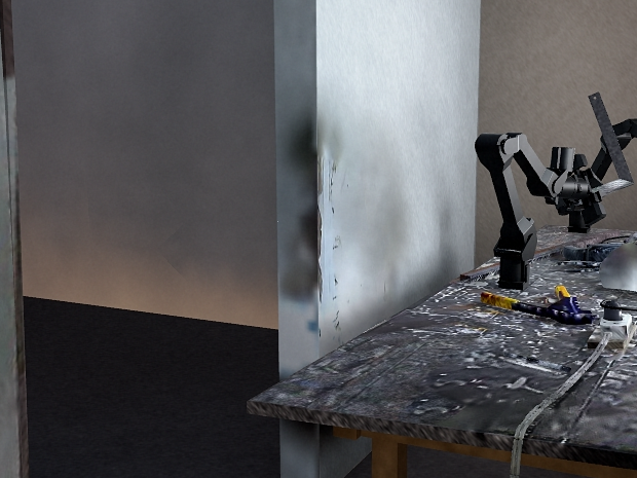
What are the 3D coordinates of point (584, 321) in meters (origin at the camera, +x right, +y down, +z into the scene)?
(0.561, 0.173, 1.901)

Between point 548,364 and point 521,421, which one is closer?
point 521,421

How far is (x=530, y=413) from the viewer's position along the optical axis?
1.37 metres

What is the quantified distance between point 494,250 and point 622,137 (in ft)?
2.51

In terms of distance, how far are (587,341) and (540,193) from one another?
0.61 meters

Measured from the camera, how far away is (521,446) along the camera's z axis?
130.8 cm

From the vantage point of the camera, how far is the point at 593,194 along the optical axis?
7.718 feet

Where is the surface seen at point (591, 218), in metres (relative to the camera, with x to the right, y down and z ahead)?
(0.708, -0.053, 2.340)

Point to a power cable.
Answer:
[515, 462]

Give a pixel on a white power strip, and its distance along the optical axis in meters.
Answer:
(621, 337), 1.744 meters

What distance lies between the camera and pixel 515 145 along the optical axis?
209.3cm

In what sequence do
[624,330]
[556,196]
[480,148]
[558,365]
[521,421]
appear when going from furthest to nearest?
[556,196] > [480,148] > [624,330] > [558,365] > [521,421]

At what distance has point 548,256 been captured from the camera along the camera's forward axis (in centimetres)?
256.3

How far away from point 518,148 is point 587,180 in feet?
1.12

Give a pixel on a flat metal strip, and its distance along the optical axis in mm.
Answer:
(623,168), 2421 mm

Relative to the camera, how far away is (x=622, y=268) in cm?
218.7

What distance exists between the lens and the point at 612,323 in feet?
5.78

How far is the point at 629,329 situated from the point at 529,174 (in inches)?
22.20

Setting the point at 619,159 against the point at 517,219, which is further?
the point at 619,159

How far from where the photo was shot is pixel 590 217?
2.34m
